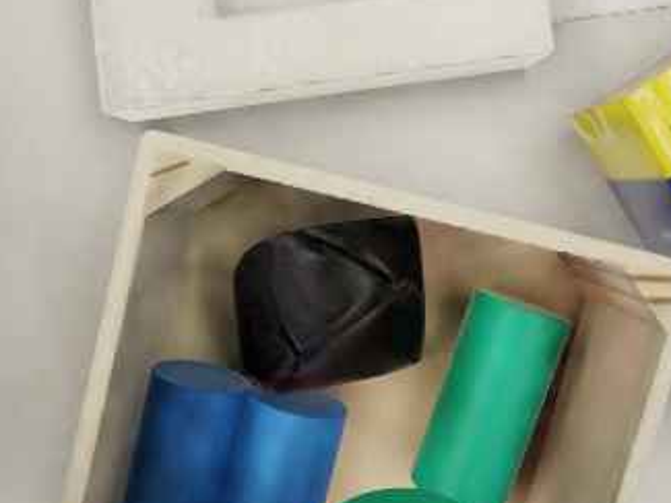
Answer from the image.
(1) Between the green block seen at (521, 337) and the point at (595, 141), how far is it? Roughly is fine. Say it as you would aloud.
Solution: six centimetres
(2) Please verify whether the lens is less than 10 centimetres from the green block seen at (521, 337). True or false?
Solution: false
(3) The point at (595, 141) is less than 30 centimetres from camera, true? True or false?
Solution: true
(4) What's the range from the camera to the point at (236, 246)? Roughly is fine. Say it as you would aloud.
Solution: twenty-two centimetres
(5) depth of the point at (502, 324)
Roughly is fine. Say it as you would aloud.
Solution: nineteen centimetres
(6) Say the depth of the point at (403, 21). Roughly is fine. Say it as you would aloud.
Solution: nineteen centimetres
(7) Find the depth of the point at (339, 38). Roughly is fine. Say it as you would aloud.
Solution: nineteen centimetres
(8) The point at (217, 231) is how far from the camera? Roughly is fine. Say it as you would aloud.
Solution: twenty-two centimetres
